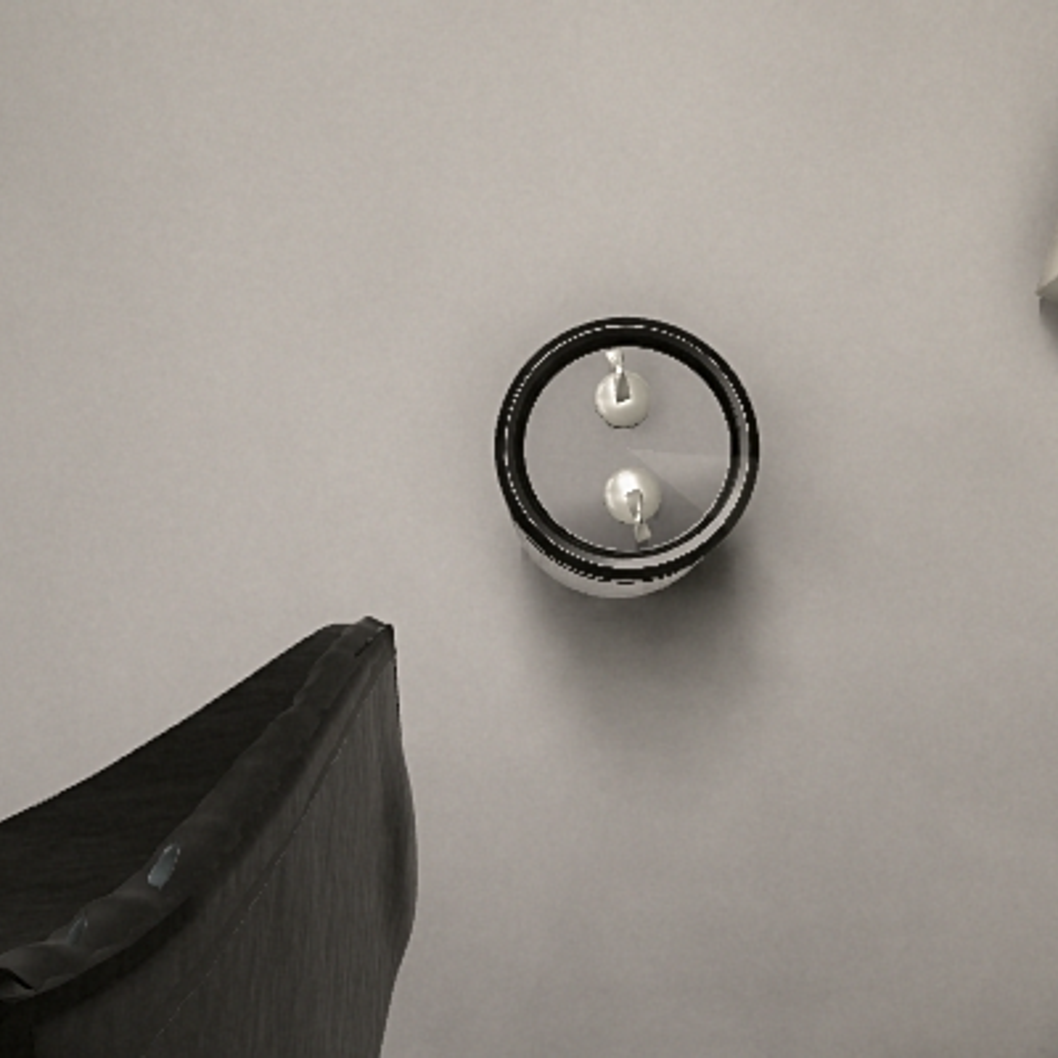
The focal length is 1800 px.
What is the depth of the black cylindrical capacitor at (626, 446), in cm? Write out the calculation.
Actual size: about 2.9 cm
Opposite edges: (585, 322), (671, 582)
Size in the image = sqrt((671 - 585)^2 + (582 - 322)^2) = 274 px
Distance from the camera = focal length * actual size / size in the image = 1800 * 2.9 / 274 = 19.1 cm
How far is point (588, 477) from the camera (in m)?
0.188
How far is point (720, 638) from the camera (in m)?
0.231
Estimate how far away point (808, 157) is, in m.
0.237
